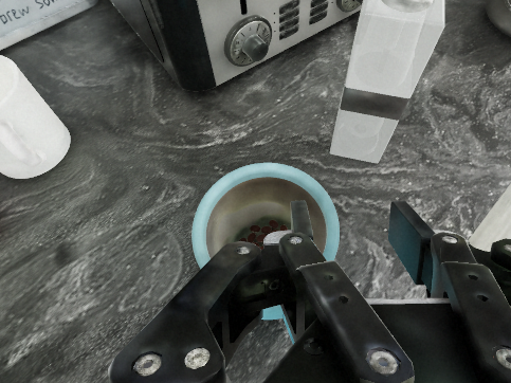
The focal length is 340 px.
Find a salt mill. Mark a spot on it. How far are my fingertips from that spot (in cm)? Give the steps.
Where the fingertips would meet: pixel (347, 218), depth ≈ 17.0 cm
Salt mill: pixel (390, 37), depth ≈ 20.1 cm
Forward = object depth − fingertip depth = 20.1 − 17.0 = 3.1 cm
Right of the fingertips ≈ 3.1 cm
Down from the fingertips ≈ -10.0 cm
Distance = √(forward² + right² + down²) = √(3.1² + 3.1² + (-10.0)²) = 10.9 cm
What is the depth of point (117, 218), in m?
0.29
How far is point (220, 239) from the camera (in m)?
0.24
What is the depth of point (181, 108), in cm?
34.8
